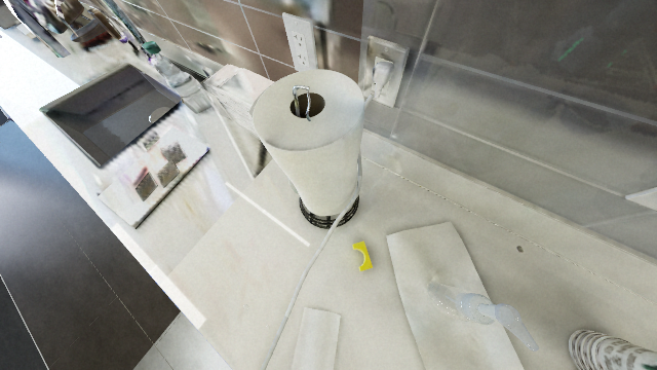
Find out if the power cable @ (316, 254) is farther than 0.7 m from the camera
Return a boolean.
False
What is the depth value of the white paper @ (321, 354) (meters)?
~0.396 m.
What depth does the camera see the point at (231, 305) at (meters)?
~0.450 m.
